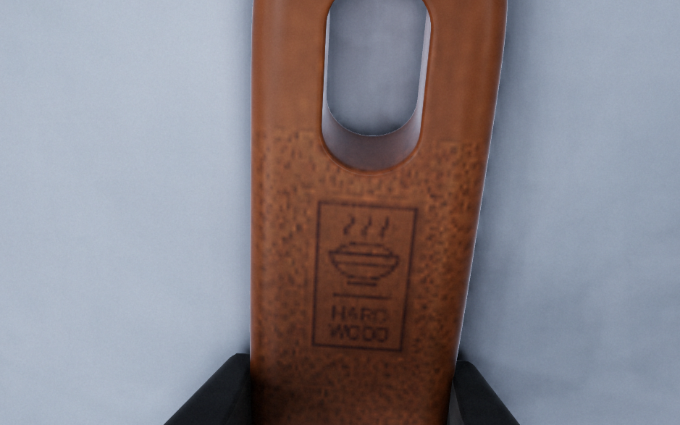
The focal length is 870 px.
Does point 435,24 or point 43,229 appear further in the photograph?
point 43,229

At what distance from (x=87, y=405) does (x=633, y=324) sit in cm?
7.5

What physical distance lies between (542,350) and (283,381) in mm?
34

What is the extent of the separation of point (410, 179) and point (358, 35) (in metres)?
0.016

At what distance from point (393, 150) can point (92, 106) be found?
0.034 m

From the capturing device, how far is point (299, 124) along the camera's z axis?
88mm

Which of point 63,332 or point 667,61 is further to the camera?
point 63,332

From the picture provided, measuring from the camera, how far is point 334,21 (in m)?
0.091

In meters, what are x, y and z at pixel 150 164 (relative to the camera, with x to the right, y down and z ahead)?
(-0.022, -0.006, 0.101)

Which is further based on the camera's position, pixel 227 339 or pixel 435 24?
pixel 227 339

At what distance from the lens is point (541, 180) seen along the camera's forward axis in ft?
0.328

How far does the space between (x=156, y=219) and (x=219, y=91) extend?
0.062 ft

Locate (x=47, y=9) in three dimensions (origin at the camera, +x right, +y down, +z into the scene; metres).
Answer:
(-0.031, -0.021, 0.092)

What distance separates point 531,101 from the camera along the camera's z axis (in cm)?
9.5

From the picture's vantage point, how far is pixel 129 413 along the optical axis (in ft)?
0.401

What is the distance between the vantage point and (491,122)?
8.8 centimetres

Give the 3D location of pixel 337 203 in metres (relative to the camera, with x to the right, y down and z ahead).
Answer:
(0.000, -0.001, 0.092)

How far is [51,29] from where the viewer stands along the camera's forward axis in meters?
0.093

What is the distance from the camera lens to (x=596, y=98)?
3.71 inches

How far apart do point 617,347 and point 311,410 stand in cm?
4.0

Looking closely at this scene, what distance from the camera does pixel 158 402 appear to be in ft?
0.397
